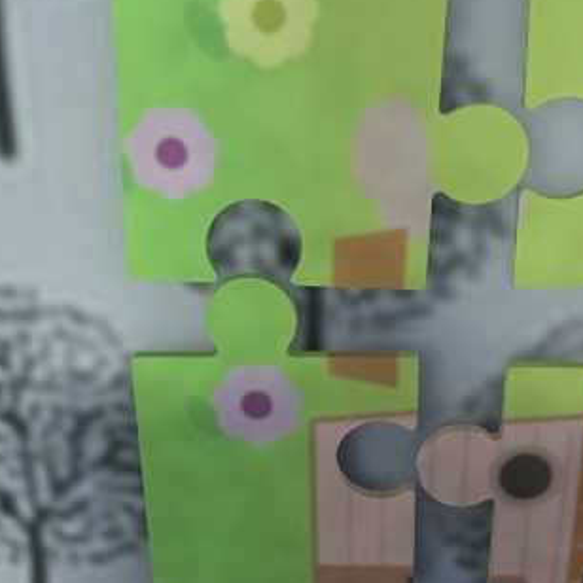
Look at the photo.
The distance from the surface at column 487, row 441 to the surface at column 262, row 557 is 1.6 inches.
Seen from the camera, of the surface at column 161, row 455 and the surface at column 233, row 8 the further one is the surface at column 161, row 455.
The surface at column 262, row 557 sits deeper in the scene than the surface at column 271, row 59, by 1.0 inches.
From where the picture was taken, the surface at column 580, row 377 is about 4.9 inches away.
